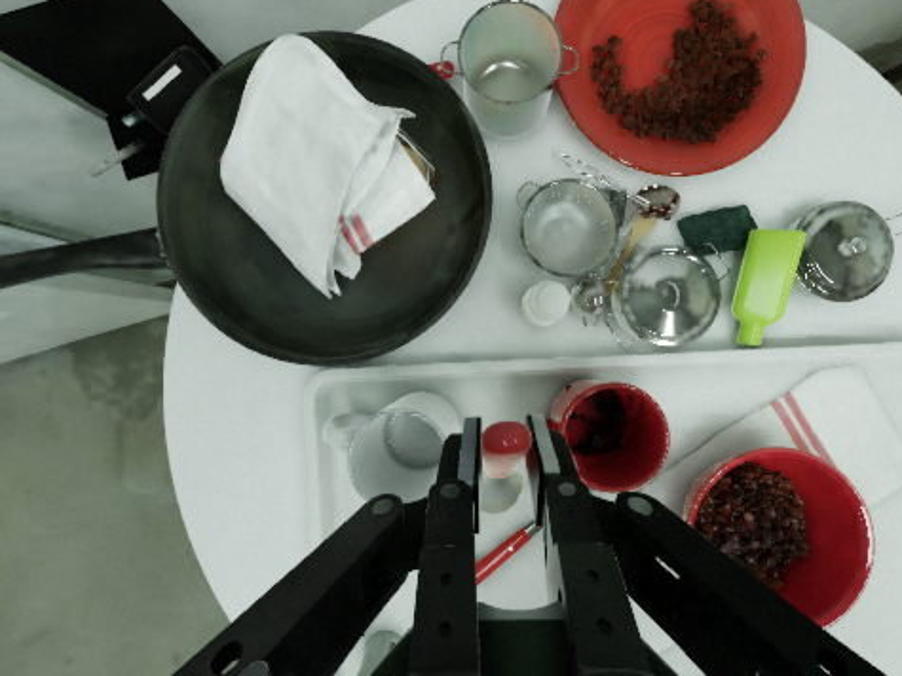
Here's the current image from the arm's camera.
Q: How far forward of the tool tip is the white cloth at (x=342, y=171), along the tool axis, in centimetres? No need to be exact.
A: 19
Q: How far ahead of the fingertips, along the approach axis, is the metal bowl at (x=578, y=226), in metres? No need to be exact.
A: 0.27
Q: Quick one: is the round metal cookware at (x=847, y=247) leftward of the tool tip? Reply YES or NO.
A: NO
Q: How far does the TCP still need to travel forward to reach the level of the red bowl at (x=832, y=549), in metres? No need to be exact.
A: 0.12
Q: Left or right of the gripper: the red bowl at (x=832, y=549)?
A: right
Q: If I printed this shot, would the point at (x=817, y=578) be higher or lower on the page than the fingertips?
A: lower
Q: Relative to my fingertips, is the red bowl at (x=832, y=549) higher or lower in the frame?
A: lower
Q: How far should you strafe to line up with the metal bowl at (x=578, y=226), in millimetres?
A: right by 90
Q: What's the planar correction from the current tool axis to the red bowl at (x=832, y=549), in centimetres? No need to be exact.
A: right by 31 / down by 22
